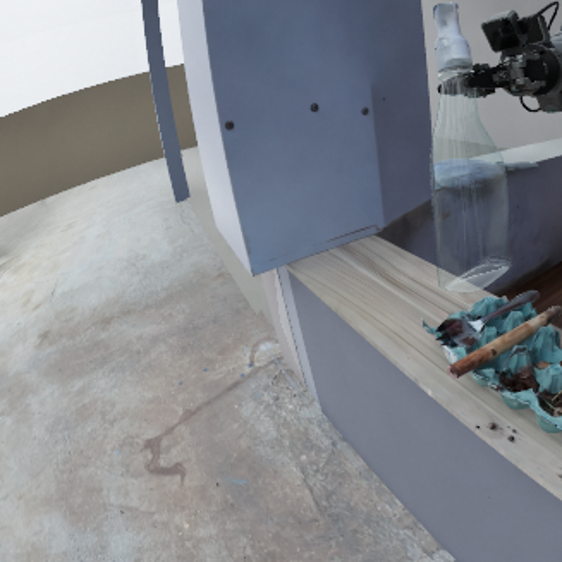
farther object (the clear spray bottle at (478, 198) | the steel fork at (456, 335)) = steel fork
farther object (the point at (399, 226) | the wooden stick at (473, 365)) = point at (399, 226)
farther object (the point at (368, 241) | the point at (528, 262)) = point at (528, 262)
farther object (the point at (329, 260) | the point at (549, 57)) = point at (329, 260)
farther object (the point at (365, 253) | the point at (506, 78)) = point at (365, 253)
